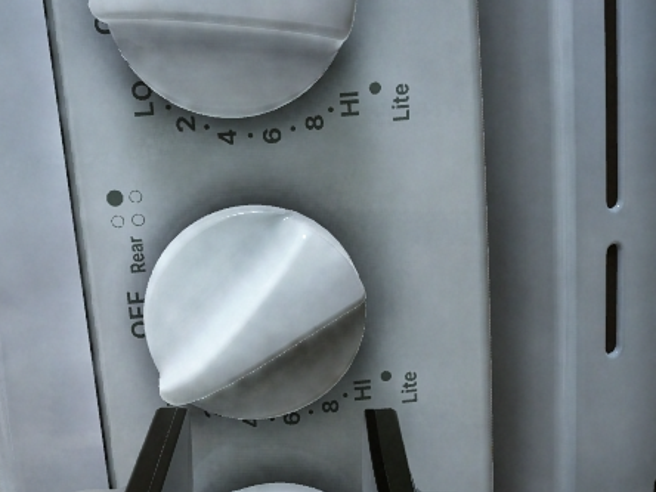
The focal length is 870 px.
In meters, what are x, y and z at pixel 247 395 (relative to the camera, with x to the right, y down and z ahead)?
(-0.019, 0.034, 0.200)

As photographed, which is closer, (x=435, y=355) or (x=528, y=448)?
(x=435, y=355)

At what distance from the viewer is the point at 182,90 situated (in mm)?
181

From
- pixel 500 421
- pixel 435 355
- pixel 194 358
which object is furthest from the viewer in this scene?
pixel 500 421

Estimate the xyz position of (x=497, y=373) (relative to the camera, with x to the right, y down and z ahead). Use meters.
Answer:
(0.052, 0.039, 0.271)

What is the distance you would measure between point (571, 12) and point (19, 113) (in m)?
0.136

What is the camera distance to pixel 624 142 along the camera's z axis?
0.783 feet

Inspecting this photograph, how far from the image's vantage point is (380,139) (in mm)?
202

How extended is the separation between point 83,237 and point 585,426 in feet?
0.494

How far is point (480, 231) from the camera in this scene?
0.210 metres

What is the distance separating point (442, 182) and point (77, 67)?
0.087 m

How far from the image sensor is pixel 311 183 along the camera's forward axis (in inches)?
7.99

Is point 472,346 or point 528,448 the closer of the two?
point 472,346

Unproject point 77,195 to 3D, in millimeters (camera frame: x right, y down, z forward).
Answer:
(-57, -12, 198)

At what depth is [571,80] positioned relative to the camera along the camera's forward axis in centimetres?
22.6

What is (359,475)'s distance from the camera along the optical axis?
0.223 metres

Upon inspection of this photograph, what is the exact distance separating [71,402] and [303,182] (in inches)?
3.02

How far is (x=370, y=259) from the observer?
0.209 metres

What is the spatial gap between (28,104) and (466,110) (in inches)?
3.86

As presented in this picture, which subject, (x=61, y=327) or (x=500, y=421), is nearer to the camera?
(x=61, y=327)

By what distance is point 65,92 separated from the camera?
192 mm

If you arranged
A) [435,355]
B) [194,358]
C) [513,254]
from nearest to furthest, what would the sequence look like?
[194,358], [435,355], [513,254]
